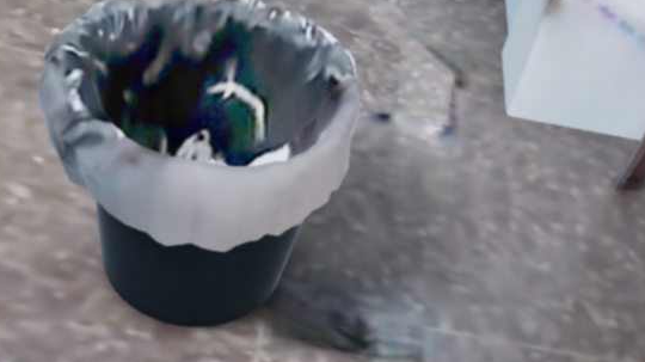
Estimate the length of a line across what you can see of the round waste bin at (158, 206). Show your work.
Actual size: about 24.3 cm
Opposite edges: (89, 193), (356, 83)
Size in the image = sqrt((356 - 89)^2 + (193 - 83)^2) = 289 px
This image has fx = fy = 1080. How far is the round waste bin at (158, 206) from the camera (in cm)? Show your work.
Distance from the camera = focal length * actual size / size in the image = 1080 * 24.3 / 289 = 90.8 cm
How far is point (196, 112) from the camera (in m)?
1.069
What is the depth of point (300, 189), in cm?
87.0
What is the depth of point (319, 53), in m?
0.981
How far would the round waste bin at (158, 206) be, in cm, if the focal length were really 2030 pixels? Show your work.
Distance from the camera = focal length * actual size / size in the image = 2030 * 24.3 / 289 = 170.7 cm
